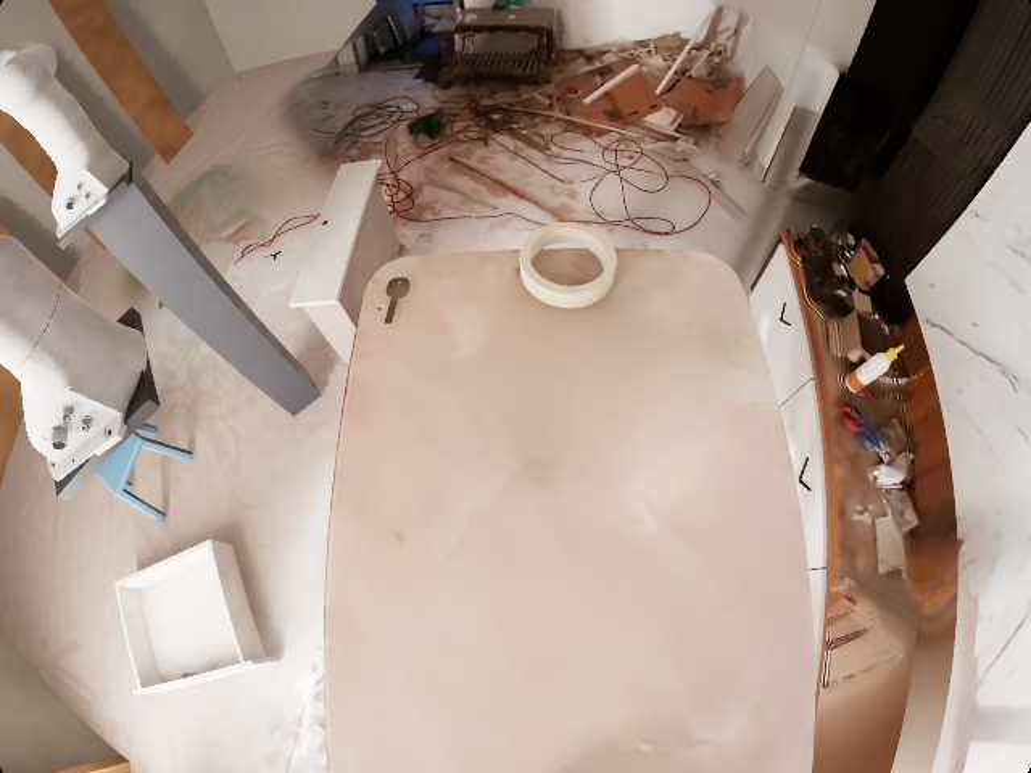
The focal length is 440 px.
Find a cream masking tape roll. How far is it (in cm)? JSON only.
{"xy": [603, 250], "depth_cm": 41.1}
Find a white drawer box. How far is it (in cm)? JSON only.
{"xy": [203, 624], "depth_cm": 119.9}
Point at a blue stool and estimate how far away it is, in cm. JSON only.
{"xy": [113, 477], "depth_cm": 116.8}
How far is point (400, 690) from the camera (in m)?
0.272
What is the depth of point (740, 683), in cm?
26.1
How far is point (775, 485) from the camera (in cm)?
32.7
